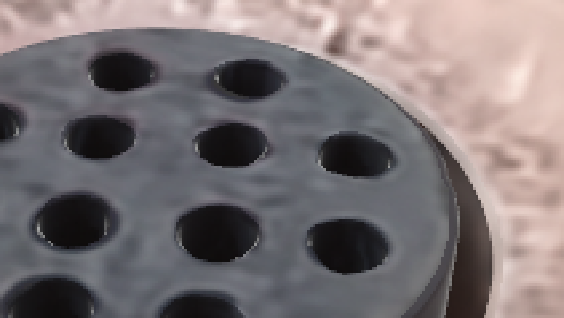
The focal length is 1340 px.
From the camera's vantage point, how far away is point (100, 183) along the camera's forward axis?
223 mm

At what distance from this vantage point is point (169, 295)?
20.2cm

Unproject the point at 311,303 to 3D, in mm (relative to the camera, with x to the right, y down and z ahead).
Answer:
(4, 22, 203)

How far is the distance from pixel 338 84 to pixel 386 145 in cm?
2.0

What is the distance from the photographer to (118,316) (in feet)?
0.649

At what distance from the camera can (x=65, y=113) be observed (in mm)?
238

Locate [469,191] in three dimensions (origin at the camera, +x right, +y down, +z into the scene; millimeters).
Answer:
(33, 6, 238)

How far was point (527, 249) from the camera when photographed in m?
0.221

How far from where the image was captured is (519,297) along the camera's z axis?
213mm

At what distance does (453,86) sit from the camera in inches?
10.00

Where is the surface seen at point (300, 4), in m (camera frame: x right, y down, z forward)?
(0.004, -0.032, 0.272)

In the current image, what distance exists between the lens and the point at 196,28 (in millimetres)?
270

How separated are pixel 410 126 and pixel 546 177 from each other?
2.5 centimetres

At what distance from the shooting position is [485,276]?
23.2 centimetres

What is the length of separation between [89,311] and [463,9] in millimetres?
101

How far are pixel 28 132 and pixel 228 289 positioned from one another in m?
0.053

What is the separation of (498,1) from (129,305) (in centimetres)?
10.1

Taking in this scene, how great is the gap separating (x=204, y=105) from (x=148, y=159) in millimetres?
19
